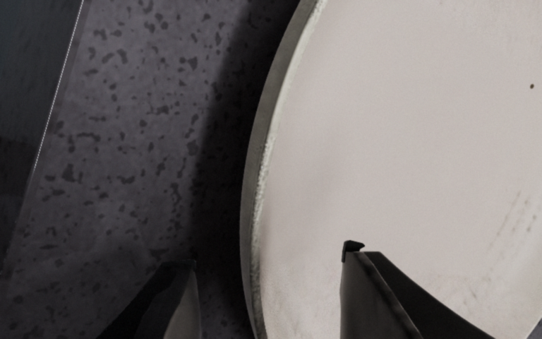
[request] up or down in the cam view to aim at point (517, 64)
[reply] For the fingers to point right at point (517, 64), the wrist-cam view says move up.
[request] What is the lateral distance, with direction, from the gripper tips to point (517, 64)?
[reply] With respect to the gripper tips, the lateral displacement of point (517, 64) is 102 millimetres to the right.
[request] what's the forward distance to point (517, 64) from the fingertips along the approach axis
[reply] In the gripper's forward direction, the gap from the tips to point (517, 64) measures 112 millimetres.
